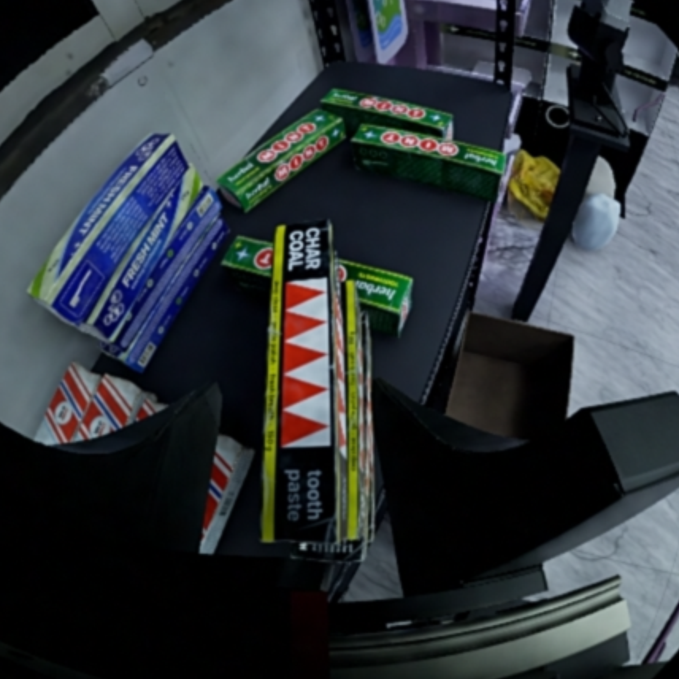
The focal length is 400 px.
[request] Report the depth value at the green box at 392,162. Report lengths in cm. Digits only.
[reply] 44.3
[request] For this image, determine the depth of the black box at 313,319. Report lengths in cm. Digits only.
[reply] 21.0
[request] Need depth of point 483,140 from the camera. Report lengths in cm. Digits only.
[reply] 48.1
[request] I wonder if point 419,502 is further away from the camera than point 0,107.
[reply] No
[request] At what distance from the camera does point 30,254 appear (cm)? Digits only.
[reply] 29.9
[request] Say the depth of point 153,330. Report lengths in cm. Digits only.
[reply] 38.8
